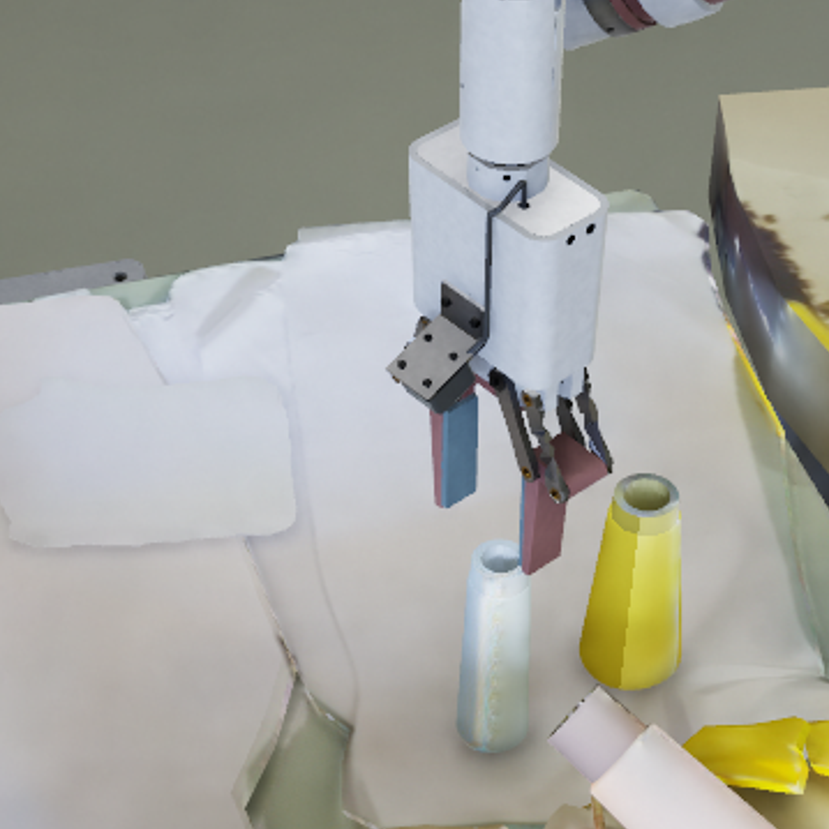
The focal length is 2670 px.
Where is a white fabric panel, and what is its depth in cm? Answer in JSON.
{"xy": [102, 493], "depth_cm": 143.1}
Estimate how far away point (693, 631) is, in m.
1.395
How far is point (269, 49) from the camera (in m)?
3.064
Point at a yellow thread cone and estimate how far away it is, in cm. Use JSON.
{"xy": [624, 645], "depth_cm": 133.7}
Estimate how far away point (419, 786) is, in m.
1.295
